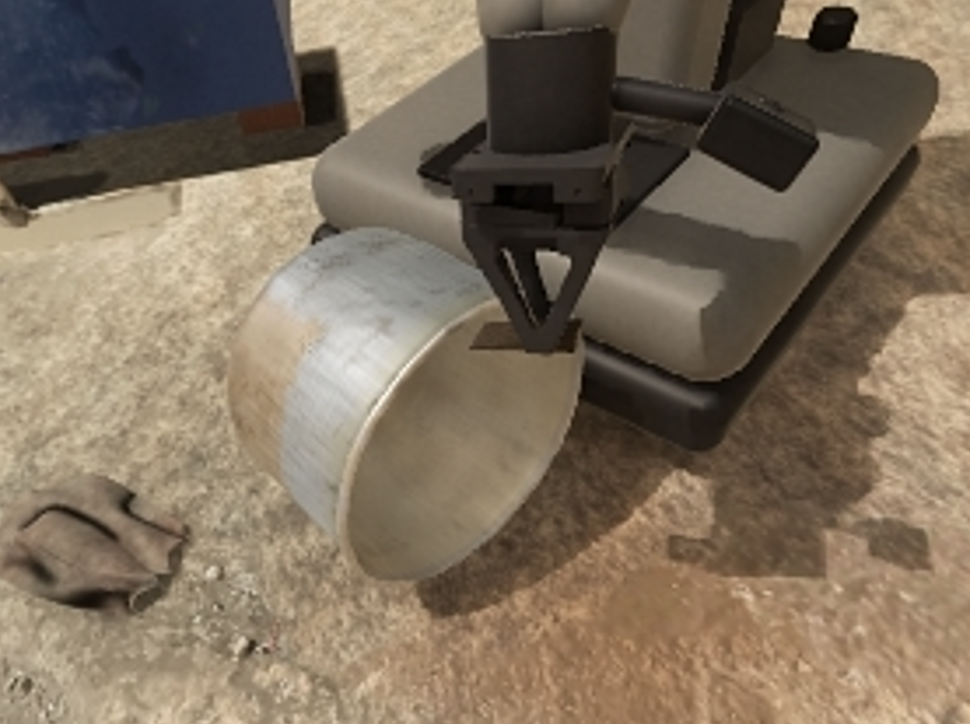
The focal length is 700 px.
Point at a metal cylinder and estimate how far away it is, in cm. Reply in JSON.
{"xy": [362, 365], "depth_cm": 45.3}
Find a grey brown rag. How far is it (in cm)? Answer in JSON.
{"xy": [82, 540], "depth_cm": 64.5}
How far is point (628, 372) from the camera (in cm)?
59.9
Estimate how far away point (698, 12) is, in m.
0.541
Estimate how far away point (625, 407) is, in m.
0.615
